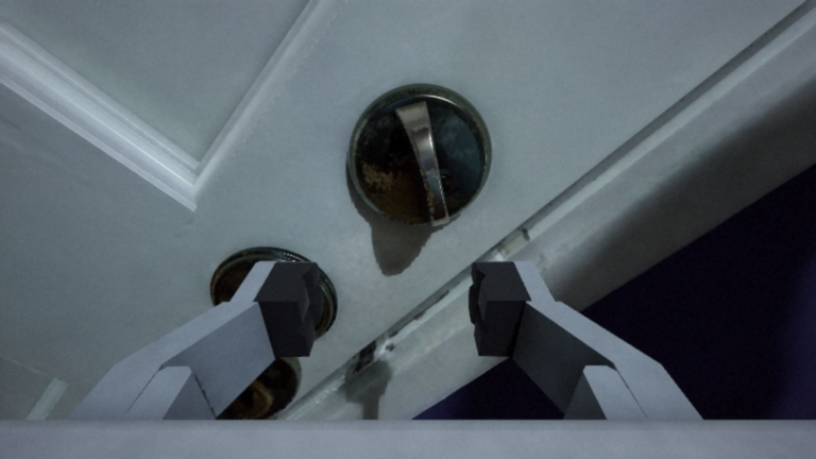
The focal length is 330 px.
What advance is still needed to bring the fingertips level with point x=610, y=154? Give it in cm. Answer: ~7.3 centimetres
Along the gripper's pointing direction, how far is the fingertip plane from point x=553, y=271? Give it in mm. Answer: ~53 millimetres
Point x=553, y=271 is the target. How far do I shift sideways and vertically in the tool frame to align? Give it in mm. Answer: 71 millimetres to the right / 38 millimetres down
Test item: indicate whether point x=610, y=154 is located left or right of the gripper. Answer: right
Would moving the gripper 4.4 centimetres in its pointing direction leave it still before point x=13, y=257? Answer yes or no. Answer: yes
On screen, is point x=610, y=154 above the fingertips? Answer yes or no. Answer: yes
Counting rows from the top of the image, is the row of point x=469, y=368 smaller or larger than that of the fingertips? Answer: larger
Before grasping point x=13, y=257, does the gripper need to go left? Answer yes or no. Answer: yes
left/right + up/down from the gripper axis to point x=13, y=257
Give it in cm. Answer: 20.4 centimetres to the left / 4.3 centimetres down
